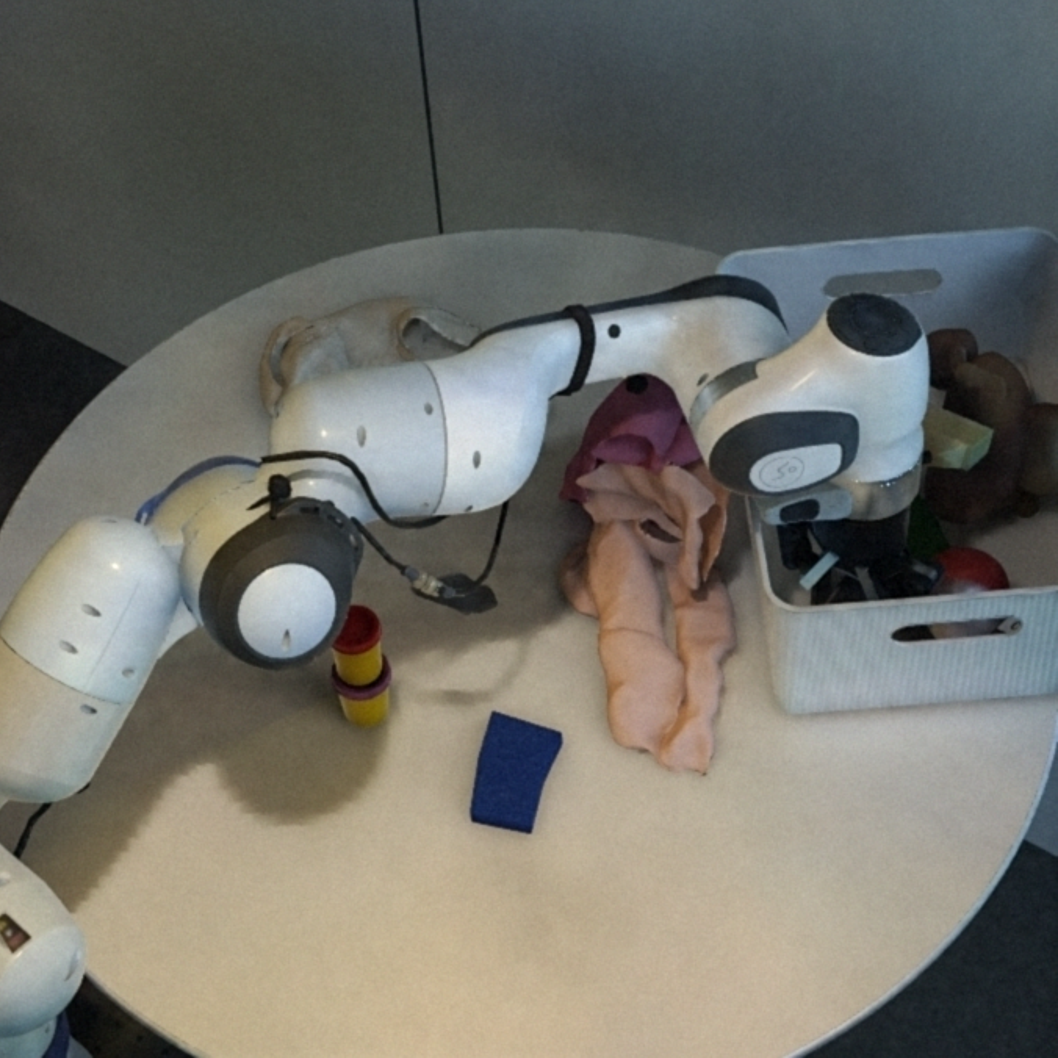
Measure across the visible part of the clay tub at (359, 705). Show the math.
Physical span: about 3.9 cm
Opposite edges: (339, 697), (387, 687)
Span in pixels = sqrt((387 - 339)^2 + (697 - 687)^2) = 49 px
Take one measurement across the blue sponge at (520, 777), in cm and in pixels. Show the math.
Physical span: about 5.7 cm
Opposite edges: (477, 764), (544, 785)
Span in pixels = sqrt((544 - 477)^2 + (785 - 764)^2) = 70 px
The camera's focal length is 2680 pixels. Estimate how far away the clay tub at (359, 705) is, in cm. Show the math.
Distance from the camera = focal length * physical span / span in pixels = 2680 * 3.9 / 49 = 213.3 cm
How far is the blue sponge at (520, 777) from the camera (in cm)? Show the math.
Distance from the camera = focal length * physical span / span in pixels = 2680 * 5.7 / 70 = 218.2 cm
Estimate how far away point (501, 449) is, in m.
1.875
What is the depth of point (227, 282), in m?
3.574
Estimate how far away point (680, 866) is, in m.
2.084
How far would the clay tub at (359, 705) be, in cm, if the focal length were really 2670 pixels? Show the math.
Distance from the camera = focal length * physical span / span in pixels = 2670 * 3.9 / 49 = 212.5 cm
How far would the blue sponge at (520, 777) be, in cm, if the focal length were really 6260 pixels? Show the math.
Distance from the camera = focal length * physical span / span in pixels = 6260 * 5.7 / 70 = 509.7 cm
